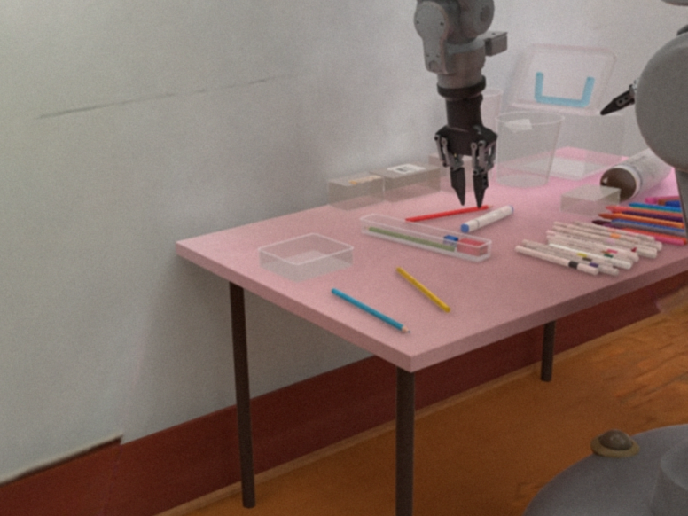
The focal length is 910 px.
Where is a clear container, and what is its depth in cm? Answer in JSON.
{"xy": [537, 143], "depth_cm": 159.6}
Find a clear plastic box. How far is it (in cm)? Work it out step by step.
Pixel: (300, 258)
Edge pixels: (263, 269), (350, 245)
Size in the image = sqrt((350 - 263)**2 + (269 - 245)**2) = 90 px
Real size ~ 13.0 cm
Depth = focal length * real size / size in the image = 910 * 13.0 / 90 = 131.4 cm
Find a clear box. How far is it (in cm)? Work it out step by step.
Pixel: (361, 185)
Edge pixels: (328, 198), (384, 185)
Size in the image = sqrt((384 - 328)**2 + (198 - 185)**2) = 57 px
Real size ~ 10.1 cm
Depth = focal length * real size / size in the image = 910 * 10.1 / 57 = 161.2 cm
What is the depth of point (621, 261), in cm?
124.1
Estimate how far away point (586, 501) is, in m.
1.140
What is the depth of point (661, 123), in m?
0.928
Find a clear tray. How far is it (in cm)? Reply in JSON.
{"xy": [576, 201], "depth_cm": 146.9}
